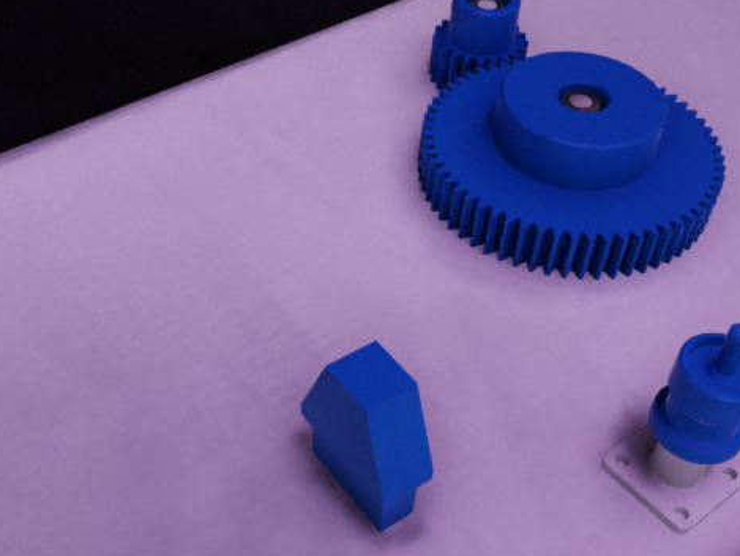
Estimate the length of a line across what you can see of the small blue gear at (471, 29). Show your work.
Real size ≈ 2.0 cm
Edge pixels: (432, 44), (518, 12)
Size in the image = √((518 − 432)² + (44 − 12)²) = 92 px
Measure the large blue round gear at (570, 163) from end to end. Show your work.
Real size ≈ 6.1 cm
Edge pixels: (419, 149), (723, 179)
Size in the image = √((723 − 419)² + (179 − 149)²) = 305 px
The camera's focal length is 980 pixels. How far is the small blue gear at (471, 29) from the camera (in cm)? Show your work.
Depth = focal length × real size / size in the image = 980 × 2.0 / 92 = 21.3 cm
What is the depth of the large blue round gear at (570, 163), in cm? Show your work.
Depth = focal length × real size / size in the image = 980 × 6.1 / 305 = 19.6 cm
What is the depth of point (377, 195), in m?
0.20
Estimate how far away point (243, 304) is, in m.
0.18
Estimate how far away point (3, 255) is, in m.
0.19
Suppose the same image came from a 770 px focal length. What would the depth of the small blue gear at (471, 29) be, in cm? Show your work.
Depth = focal length × real size / size in the image = 770 × 2.0 / 92 = 16.7 cm
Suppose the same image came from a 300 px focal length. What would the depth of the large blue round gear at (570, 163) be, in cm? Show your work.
Depth = focal length × real size / size in the image = 300 × 6.1 / 305 = 6.0 cm
